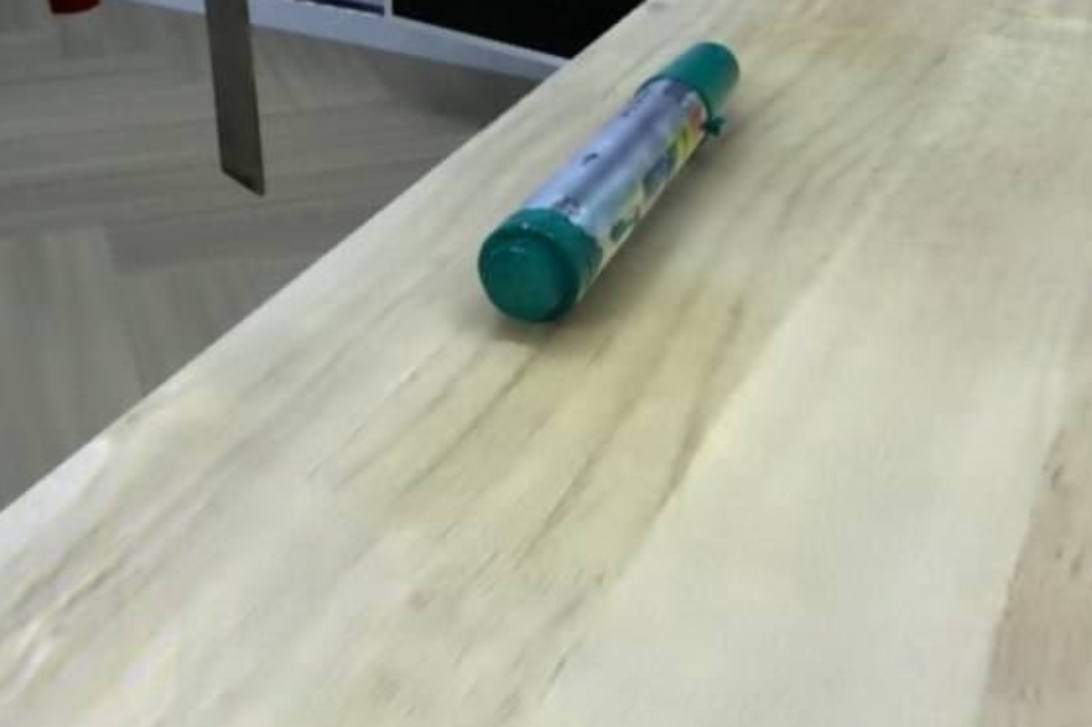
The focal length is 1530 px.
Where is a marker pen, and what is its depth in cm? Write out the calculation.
Pixel: (552, 236)
Endpoints: (562, 165), (629, 232)
Size in pixels = √((629 − 562)² + (232 − 165)²) = 95 px
True size ≈ 1.8 cm
Distance = focal length × true size / size in pixels = 1530 × 1.8 / 95 = 29.0 cm
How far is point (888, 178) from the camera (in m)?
0.336
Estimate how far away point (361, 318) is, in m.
0.275
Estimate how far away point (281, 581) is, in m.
0.211
